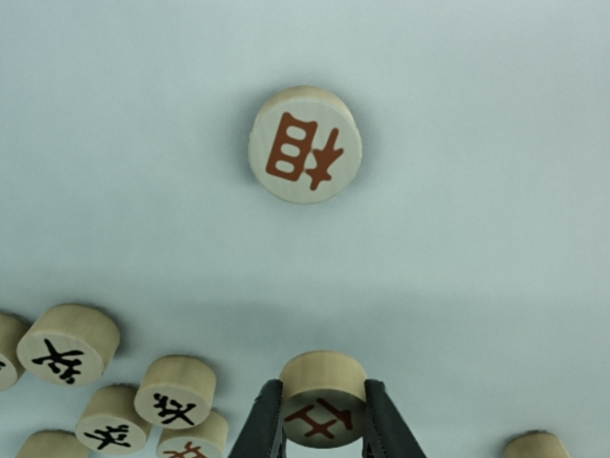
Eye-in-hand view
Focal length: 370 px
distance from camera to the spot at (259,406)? 8.8 cm from the camera.
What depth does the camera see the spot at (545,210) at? That's 10.2 cm.
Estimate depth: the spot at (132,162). It's 9.4 cm away.
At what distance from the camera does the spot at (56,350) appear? It's 11.1 cm away.
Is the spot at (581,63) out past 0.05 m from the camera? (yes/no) yes
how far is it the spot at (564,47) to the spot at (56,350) Looks like 15.3 cm.
